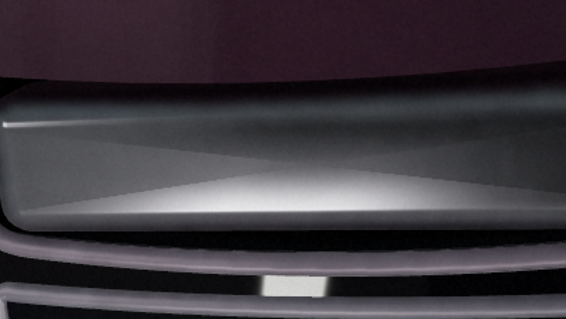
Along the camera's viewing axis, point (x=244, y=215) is 13.6 cm out.
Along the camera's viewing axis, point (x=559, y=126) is 12.5 cm out.
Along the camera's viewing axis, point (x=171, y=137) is 13.5 cm out.
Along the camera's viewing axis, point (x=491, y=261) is 13.0 cm out.
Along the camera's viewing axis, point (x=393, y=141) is 13.0 cm out.
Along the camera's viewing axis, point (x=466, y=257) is 13.1 cm out.
